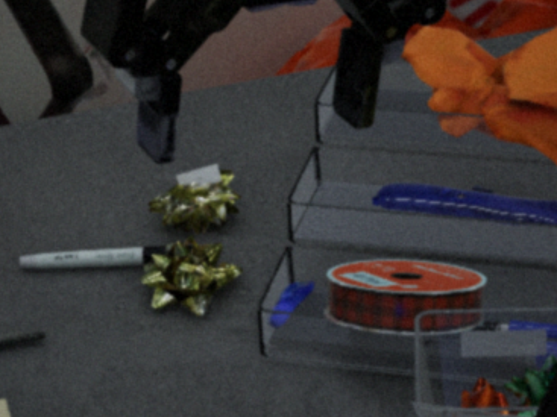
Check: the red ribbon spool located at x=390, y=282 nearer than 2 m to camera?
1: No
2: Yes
2
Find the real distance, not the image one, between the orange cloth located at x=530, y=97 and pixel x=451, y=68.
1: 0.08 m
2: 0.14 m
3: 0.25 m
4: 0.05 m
1
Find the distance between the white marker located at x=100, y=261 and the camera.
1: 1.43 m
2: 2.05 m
1
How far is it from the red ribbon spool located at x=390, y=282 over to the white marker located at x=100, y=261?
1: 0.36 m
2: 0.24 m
2
